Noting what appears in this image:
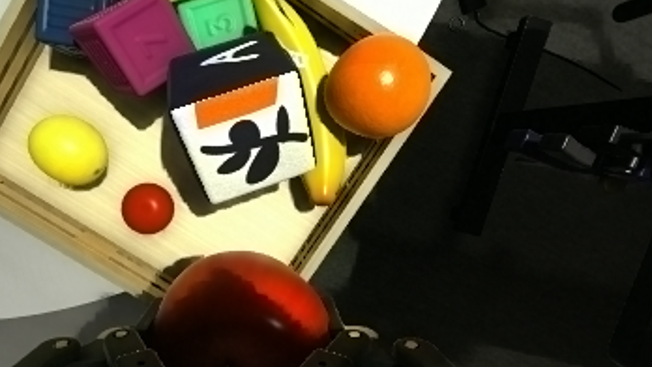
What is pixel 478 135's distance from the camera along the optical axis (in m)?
1.176

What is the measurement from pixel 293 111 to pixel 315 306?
0.119 metres

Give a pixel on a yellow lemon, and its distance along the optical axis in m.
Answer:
(55, 154), 0.249 m

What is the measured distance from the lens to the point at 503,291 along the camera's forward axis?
1249 millimetres

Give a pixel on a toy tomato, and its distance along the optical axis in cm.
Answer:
[156, 201], 28.9 cm

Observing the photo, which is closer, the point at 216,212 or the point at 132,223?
the point at 132,223

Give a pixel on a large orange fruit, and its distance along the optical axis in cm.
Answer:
(370, 75), 24.9 cm

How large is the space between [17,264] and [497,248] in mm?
1210

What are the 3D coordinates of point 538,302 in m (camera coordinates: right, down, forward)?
(0.614, 0.366, 1.275)

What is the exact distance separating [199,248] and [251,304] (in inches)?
8.59

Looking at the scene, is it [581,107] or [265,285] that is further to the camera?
[581,107]

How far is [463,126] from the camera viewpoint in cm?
116.5

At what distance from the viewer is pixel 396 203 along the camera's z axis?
1.154 m

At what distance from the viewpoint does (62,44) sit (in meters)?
0.245

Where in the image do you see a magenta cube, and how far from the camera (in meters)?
(139, 62), 0.228 meters

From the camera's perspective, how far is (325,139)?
296mm

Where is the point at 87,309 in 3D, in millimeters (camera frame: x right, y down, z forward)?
(-551, 289, 764)

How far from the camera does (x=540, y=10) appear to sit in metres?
1.167

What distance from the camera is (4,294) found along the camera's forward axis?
30.2cm

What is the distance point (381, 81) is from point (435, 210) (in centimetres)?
97.8
